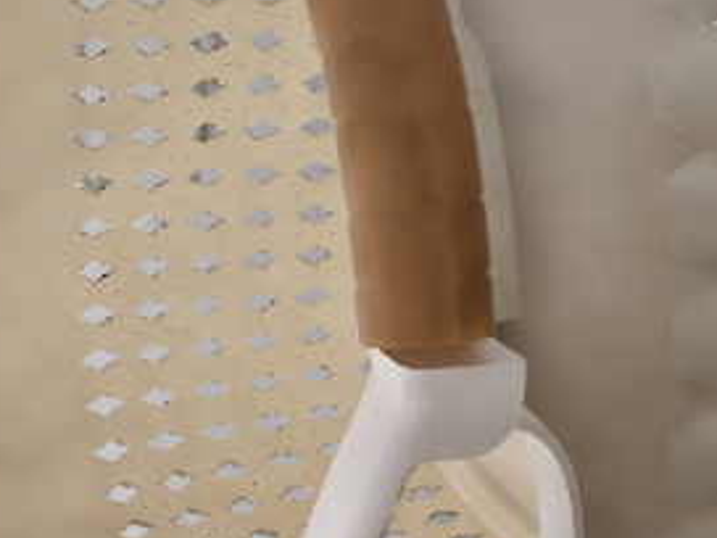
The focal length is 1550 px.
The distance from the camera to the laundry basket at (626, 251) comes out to 16.4 centimetres.
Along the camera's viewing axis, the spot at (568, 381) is 16.1 centimetres out.
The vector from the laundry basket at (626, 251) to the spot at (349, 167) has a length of 3.6 centimetres.
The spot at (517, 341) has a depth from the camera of 15.8 centimetres.
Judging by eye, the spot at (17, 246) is 41.6 centimetres from the camera.
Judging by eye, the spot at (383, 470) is 14.2 centimetres from the camera.
